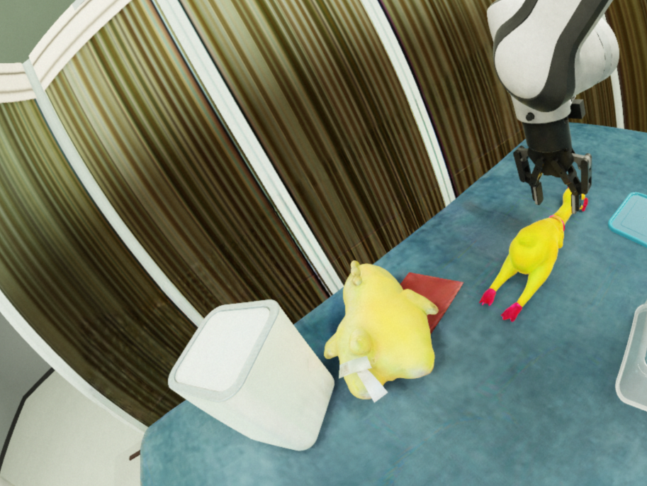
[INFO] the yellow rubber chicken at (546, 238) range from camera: 0.362 metres
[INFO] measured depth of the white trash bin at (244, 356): 0.299 metres
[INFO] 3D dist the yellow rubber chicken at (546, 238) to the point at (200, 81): 0.820 metres
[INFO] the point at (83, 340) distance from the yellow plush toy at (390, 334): 0.681 metres
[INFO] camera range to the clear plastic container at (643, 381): 0.154 metres
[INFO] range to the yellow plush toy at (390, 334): 0.338 metres
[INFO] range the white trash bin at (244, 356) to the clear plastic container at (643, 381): 0.415 metres
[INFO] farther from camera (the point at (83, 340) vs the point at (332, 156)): the point at (332, 156)
